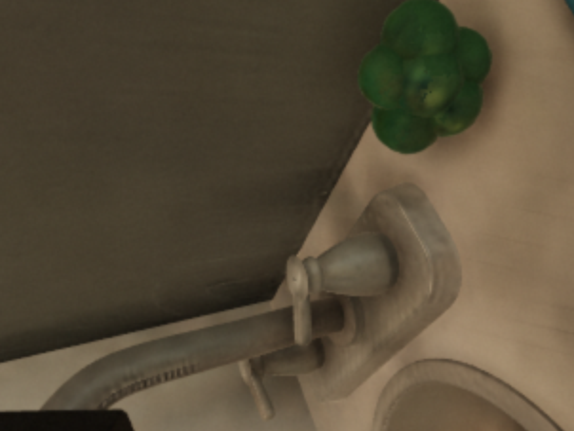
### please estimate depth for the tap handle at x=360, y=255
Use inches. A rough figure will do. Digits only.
8

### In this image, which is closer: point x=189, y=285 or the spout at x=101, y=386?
spout at x=101, y=386

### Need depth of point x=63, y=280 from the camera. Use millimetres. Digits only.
265

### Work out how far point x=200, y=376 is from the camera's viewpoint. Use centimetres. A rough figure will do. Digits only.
33

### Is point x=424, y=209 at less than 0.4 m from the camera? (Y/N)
Y

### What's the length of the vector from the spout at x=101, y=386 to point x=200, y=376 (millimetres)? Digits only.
148

